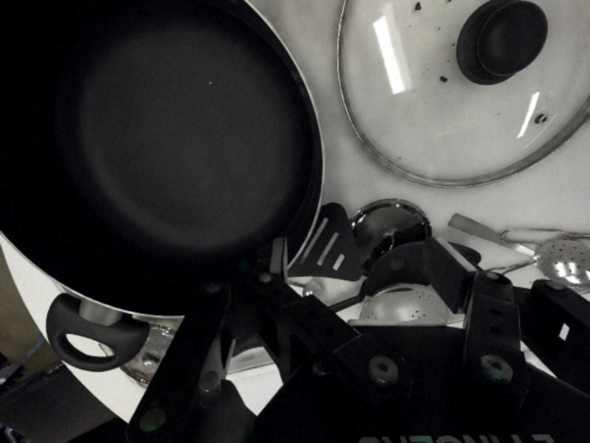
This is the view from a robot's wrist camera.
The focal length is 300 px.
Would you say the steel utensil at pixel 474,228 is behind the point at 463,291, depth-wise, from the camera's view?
Yep.
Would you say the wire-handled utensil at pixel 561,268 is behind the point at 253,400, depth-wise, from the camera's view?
Nope.
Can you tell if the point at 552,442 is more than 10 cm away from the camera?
Nope.
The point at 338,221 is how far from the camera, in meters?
About 0.281 m.
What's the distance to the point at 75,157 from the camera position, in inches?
About 11.5 in.
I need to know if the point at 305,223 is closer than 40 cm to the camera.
Yep.
